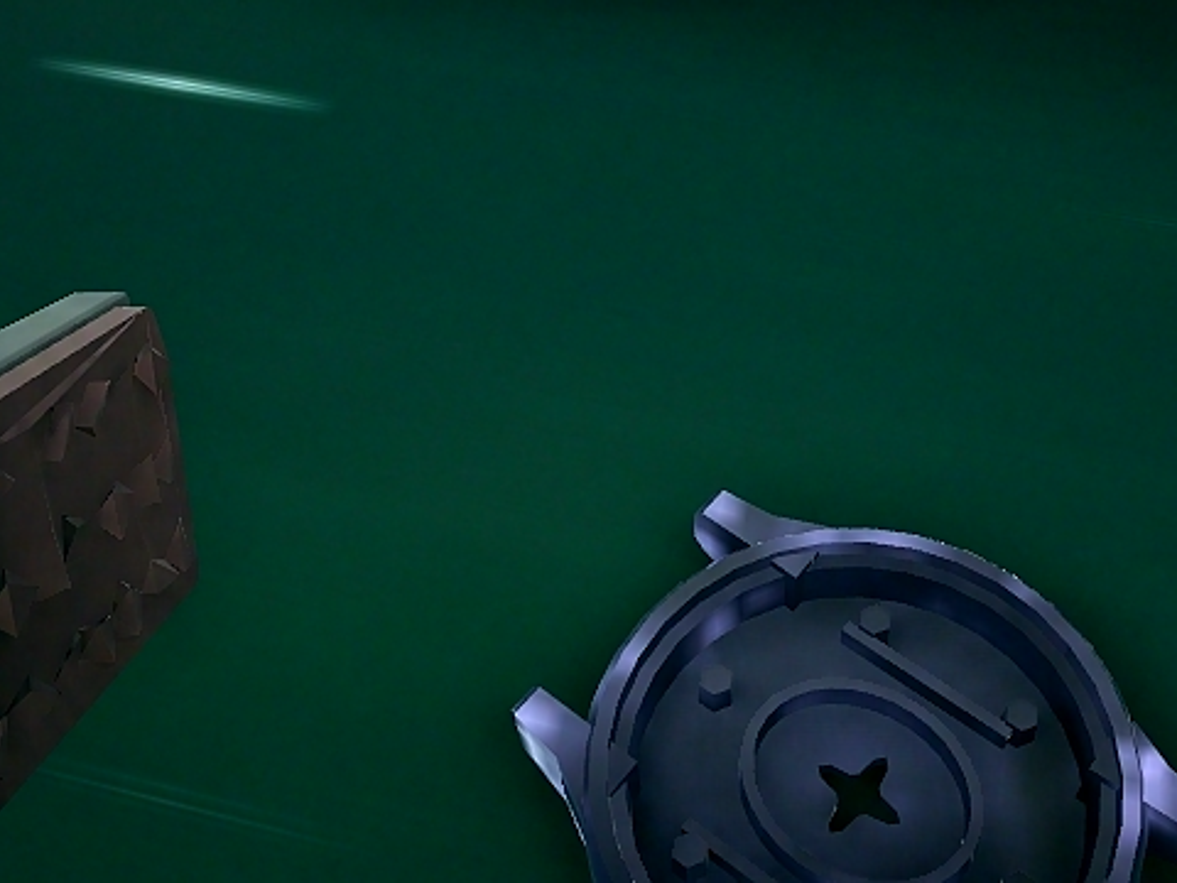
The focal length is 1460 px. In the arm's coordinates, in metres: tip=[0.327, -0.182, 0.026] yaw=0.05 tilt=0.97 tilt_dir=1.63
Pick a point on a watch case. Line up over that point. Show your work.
Watch case: at (704, 759)
Going straight down, the gripper lands at: (785, 727)
Offset right in the picture ≈ -0.007 m
Offset up in the picture ≈ -0.003 m
Picture right, in the arm's axes = (cos(yaw), sin(yaw)) = (cos(0.05), sin(0.05)) = (0.999, 0.050)
Picture up, in the arm's axes = (-sin(yaw), cos(yaw)) = (-0.050, 0.999)
Move = offset right × picture right + offset up × picture up = -0.007 × (0.999, 0.050) + (-0.003) × (-0.050, 0.999) = (-0.007, -0.003) m
Goal = tip + move = (0.327, -0.182) + (-0.007, -0.003) = (0.320, -0.185) m
Distance to move = √((-0.007)² + (-0.003)²) = 0.008 m
Lined up before moving (within 0.02 m)? 0.008 < 0.02, so yes
